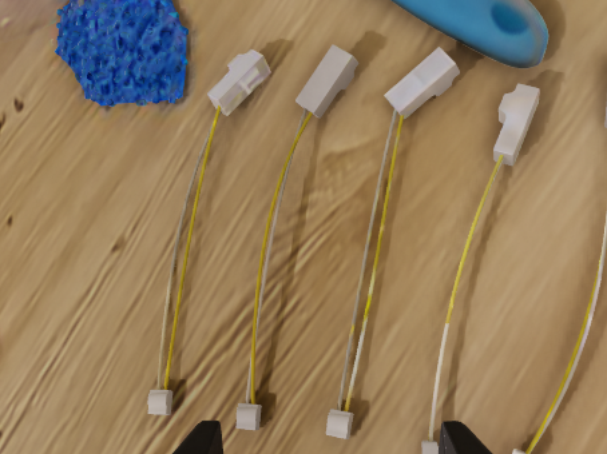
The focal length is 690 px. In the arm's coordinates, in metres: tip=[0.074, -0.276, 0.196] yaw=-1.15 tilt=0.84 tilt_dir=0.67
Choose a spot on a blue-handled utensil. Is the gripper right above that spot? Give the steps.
Blue-handled utensil: at (500, 31)
Spot straight below the gripper: (426, 453)
Gap right in the image: about 0.034 m
Gap up in the image: about 0.142 m
Image right, in the arm's axes = (cos(yaw), sin(yaw)) = (cos(-1.15), sin(-1.15)) = (0.408, -0.913)
Image up, in the arm's axes = (-sin(yaw), cos(yaw)) = (0.913, 0.408)
Move = gap right * image right + gap up * image up = 0.034 * (0.408, -0.913) + 0.142 * (0.913, 0.408) = (0.144, 0.027) m
Goal = tip + move = (0.074, -0.276) + (0.144, 0.027) = (0.218, -0.249) m
Distance to move = sqrt(0.144^2 + 0.027^2) = 0.147 m
Lined up (within 0.02 m)? 0.147 >= 0.02, so no
